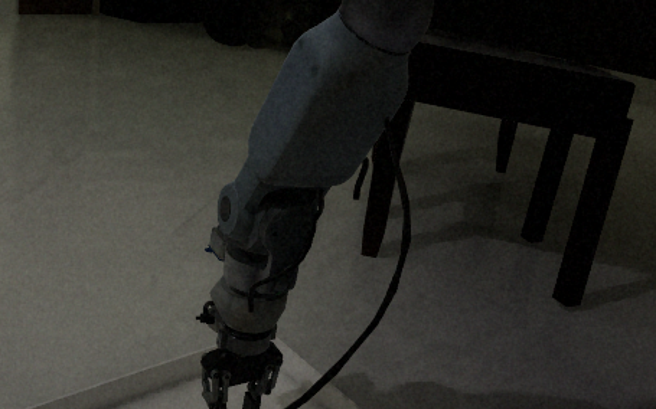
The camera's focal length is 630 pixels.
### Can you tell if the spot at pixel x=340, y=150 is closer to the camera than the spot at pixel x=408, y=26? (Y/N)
N

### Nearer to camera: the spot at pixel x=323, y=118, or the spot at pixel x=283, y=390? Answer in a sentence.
Out of the spot at pixel x=323, y=118 and the spot at pixel x=283, y=390, closest to the camera is the spot at pixel x=323, y=118.

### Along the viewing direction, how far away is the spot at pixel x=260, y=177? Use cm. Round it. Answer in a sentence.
The depth at the spot at pixel x=260, y=177 is 59 cm.

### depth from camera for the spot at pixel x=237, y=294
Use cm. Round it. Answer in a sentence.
The camera sees the spot at pixel x=237, y=294 at a depth of 68 cm.

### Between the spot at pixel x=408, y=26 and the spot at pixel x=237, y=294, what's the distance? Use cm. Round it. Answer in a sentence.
The vector from the spot at pixel x=408, y=26 to the spot at pixel x=237, y=294 has a length of 35 cm.

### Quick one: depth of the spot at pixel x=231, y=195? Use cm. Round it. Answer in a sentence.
The spot at pixel x=231, y=195 appears at a camera distance of 64 cm.

